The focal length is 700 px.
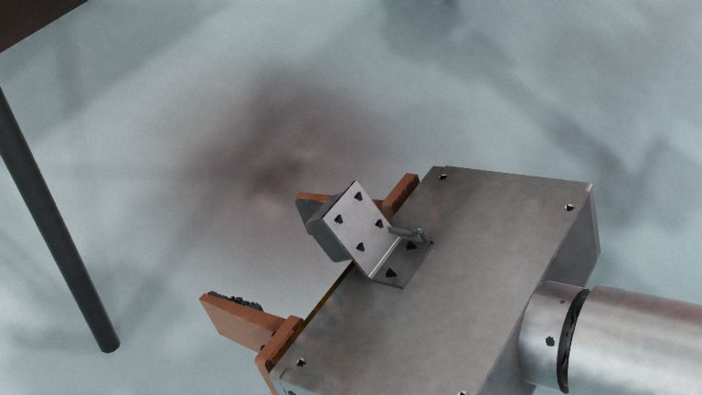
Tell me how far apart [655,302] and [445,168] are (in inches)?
5.21

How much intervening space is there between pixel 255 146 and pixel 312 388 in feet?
2.237

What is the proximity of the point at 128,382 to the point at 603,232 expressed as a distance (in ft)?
2.297

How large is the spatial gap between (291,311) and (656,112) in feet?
2.592

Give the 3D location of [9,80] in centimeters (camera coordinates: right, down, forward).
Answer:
(-42.1, -14.4, 86.0)

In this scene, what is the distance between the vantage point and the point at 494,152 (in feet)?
3.468

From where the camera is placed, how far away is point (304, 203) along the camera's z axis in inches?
15.18

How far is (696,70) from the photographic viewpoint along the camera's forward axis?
134.0 centimetres

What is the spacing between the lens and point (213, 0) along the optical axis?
1039mm

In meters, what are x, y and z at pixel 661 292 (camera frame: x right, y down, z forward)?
(0.451, 0.138, 1.015)

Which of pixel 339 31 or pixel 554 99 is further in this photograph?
pixel 554 99

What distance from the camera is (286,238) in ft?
2.843

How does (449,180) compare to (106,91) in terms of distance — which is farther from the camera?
(106,91)

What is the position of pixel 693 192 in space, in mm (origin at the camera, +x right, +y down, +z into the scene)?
(565, -8, 1152)

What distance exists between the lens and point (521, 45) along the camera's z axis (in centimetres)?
121.2

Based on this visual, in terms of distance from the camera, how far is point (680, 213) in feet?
3.659

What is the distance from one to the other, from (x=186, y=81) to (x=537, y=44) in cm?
62.8

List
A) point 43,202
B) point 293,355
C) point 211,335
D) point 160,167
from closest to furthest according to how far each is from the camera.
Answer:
point 293,355 → point 43,202 → point 211,335 → point 160,167

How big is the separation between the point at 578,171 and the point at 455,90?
0.755ft

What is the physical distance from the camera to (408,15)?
3.805ft

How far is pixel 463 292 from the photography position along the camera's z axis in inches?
11.14

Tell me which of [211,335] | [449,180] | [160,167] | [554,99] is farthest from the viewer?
[554,99]

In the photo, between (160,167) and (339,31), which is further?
(339,31)
